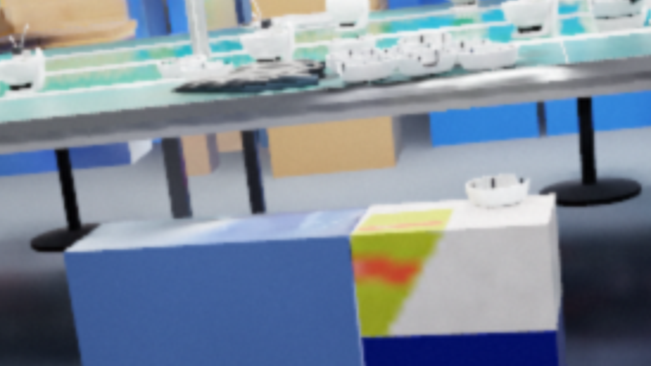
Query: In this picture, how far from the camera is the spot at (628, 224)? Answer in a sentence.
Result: It's roughly 4.28 meters from the lens.
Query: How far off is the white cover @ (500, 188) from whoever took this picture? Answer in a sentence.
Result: I'd say 2.56 meters.
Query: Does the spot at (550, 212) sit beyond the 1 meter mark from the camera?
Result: Yes.
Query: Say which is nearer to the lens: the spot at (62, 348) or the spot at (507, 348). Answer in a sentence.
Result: The closer one is the spot at (507, 348).
